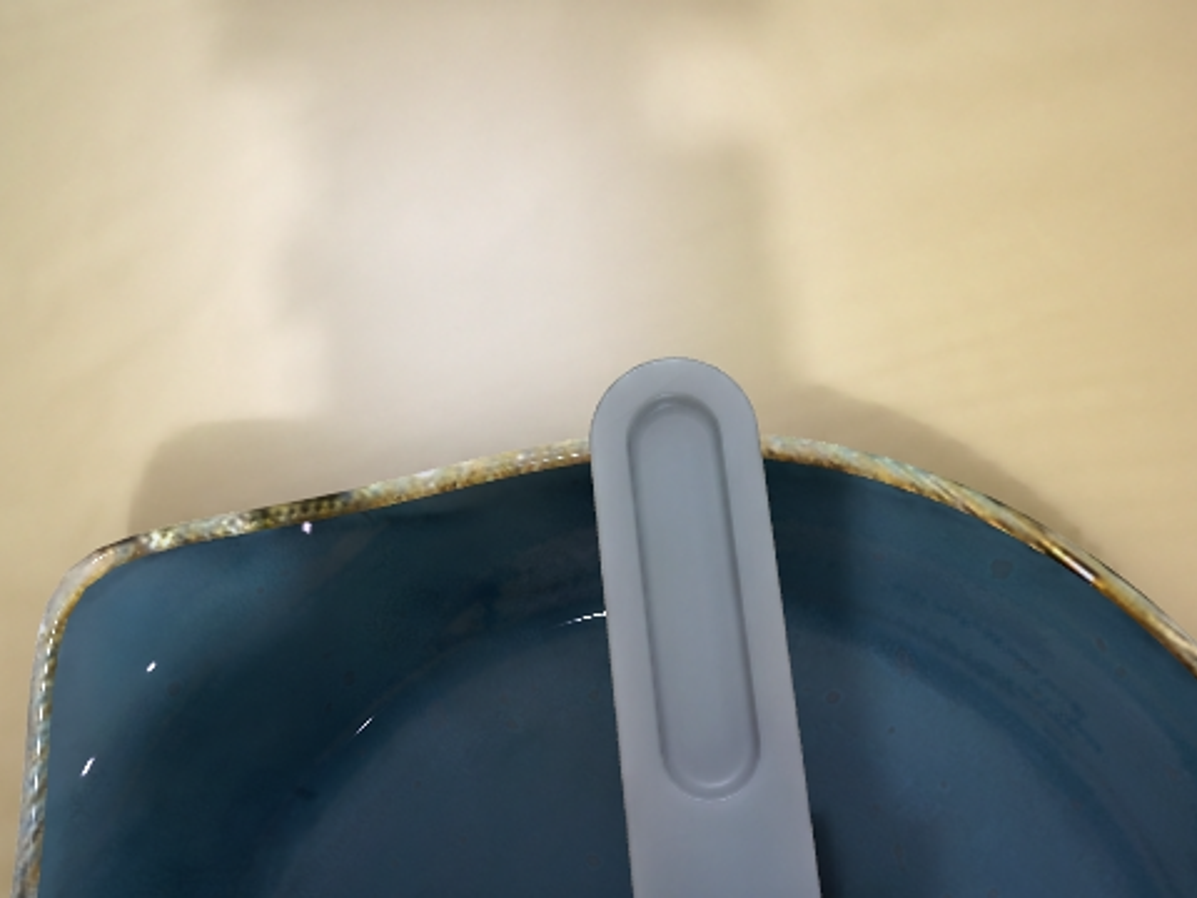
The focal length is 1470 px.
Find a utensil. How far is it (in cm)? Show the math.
Position in the image: (719, 834)
Edges: (608, 640), (785, 623)
Size in the image = √((785 − 608)² + (640 − 623)²) = 178 px
True size ≈ 1.9 cm
Depth = focal length × true size ÷ size in the image = 1470 × 1.9 ÷ 178 = 15.7 cm
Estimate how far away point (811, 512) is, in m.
0.22
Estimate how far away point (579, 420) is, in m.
0.25
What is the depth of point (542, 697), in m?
0.23
